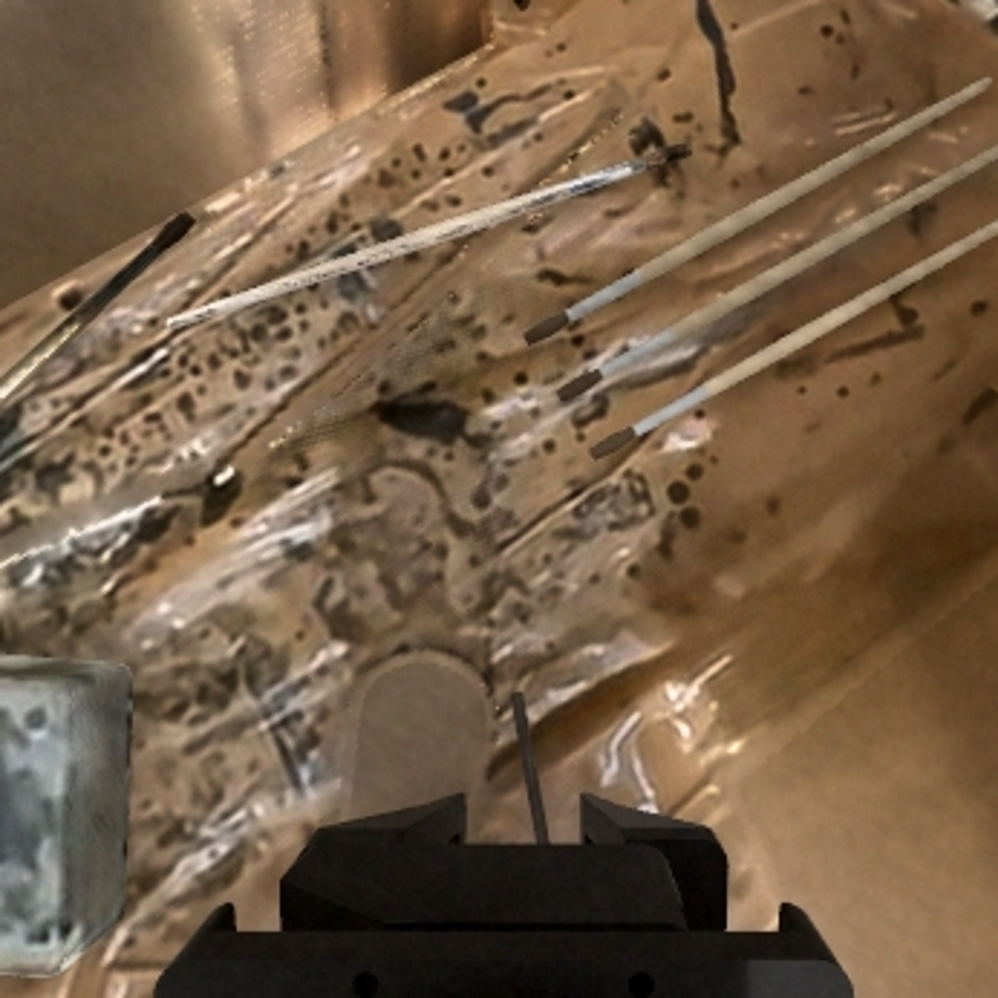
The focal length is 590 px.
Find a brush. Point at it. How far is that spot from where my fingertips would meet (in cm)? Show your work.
Where the fingertips would meet: pixel (523, 816), depth ≈ 19.0 cm
Brush: pixel (777, 197), depth ≈ 19.4 cm
Forward = object depth − fingertip depth = 19.4 − 19.0 = 0.4 cm
Right of the fingertips ≈ 8.3 cm
Down from the fingertips ≈ -20.0 cm
Total distance = √(forward² + right² + down²) = √(0.4² + 8.3² + (-20.0)²) = 21.7 cm
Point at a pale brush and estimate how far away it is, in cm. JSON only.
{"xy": [708, 390], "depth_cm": 19.1}
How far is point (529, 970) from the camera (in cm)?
8.6
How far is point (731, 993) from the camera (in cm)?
8.6
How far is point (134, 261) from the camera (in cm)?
19.4
